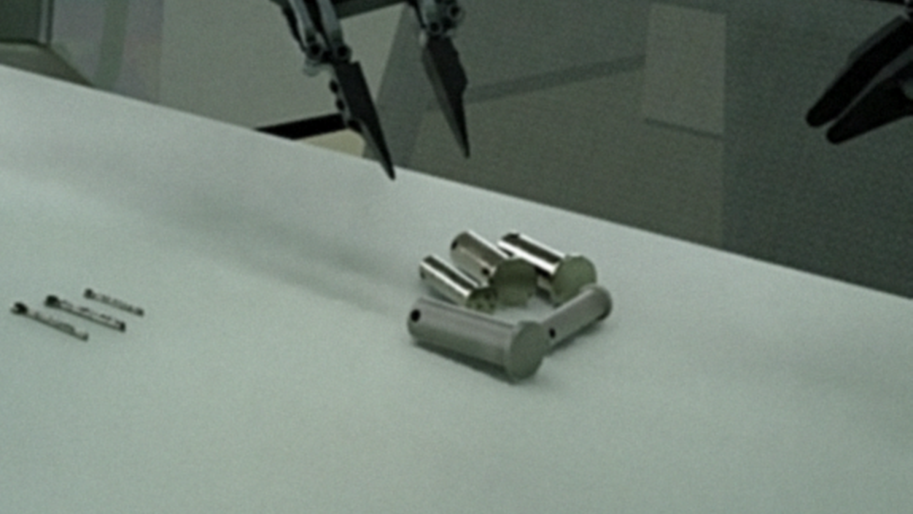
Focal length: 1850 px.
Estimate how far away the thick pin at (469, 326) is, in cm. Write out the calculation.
Actual size ~ 6.8 cm
Edges: (412, 304), (543, 356)
Size in the image = sqrt((543 - 412)**2 + (356 - 304)**2) = 141 px
Distance from the camera = focal length * actual size / size in the image = 1850 * 6.8 / 141 = 89.2 cm
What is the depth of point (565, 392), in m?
0.81
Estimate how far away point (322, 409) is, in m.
0.77
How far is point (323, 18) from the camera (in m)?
0.90
